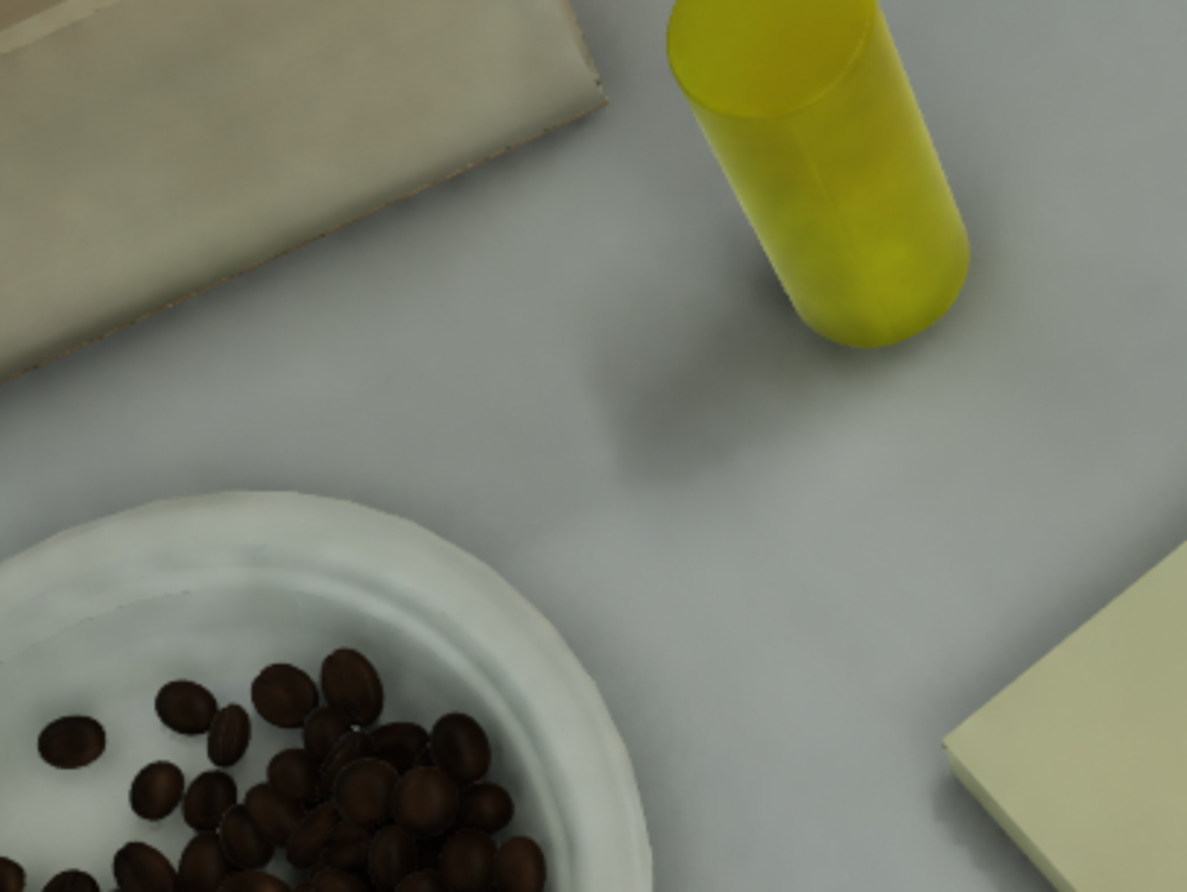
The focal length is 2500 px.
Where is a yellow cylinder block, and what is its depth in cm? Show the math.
Pixel: (866, 267)
Endpoints: (731, 185), (914, 93)
Size in pixels = √((914 - 731)² + (185 - 93)²) = 205 px
Actual size ≈ 2.8 cm
Depth = focal length · actual size / size in pixels = 2500 · 2.8 / 205 = 34.1 cm
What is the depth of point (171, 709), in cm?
37.5
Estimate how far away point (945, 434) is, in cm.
37.0
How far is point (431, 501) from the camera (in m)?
0.39
